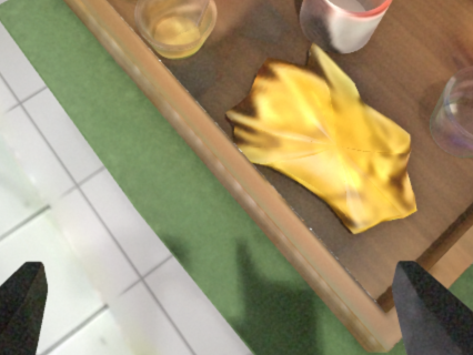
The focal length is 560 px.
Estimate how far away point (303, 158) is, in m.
0.411
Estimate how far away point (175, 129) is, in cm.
44.5
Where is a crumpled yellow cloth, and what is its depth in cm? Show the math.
Position in the image: (341, 155)
Opposite edges: (256, 75), (401, 218)
Apparent size = sqrt((401 - 256)**2 + (218 - 75)**2) = 204 px
Actual size ~ 14.9 cm
Distance from the camera = focal length * actual size / apparent size = 560 * 14.9 / 204 = 40.9 cm
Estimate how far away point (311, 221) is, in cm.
41.5
